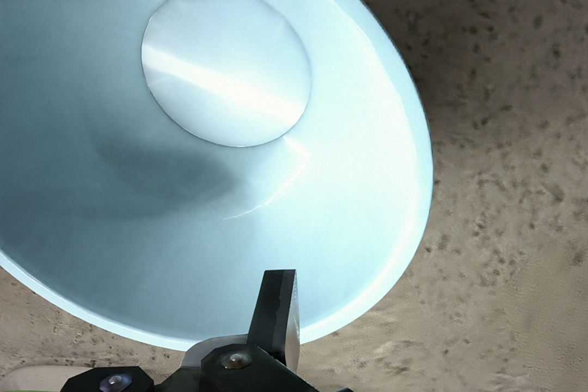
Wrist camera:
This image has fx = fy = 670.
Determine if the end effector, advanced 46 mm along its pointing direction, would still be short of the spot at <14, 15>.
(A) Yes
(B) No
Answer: (A)
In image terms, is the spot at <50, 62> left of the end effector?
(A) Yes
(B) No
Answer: (A)
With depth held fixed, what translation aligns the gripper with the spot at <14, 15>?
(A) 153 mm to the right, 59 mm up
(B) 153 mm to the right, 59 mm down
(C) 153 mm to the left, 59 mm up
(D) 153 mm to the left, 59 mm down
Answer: (C)
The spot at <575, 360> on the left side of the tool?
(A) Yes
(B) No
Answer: (B)
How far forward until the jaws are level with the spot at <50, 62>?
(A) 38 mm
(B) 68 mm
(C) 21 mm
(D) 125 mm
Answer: (D)
